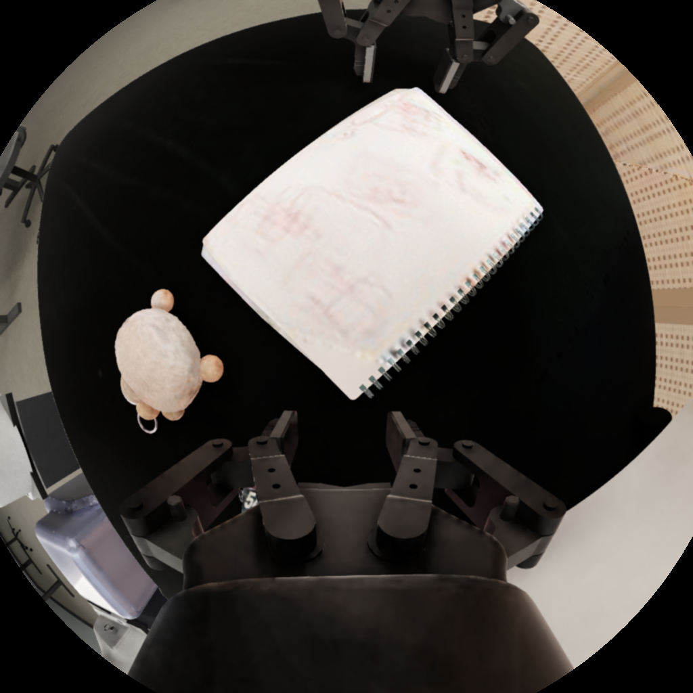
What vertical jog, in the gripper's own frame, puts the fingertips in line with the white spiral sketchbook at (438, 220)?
Move the gripper 5.0 inches up.
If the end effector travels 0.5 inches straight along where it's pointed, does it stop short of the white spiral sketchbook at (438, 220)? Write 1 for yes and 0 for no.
1
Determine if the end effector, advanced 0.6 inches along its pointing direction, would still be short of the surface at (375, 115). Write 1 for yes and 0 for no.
1
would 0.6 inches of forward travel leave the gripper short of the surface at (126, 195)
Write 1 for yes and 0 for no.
1
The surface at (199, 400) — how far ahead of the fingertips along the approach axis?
Around 1.1 inches to go.
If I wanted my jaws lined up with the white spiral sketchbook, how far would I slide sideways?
I'd say 2.5 inches right.
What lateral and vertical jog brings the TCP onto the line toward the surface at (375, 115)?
1.0 inches right and 8.5 inches up, roughly.
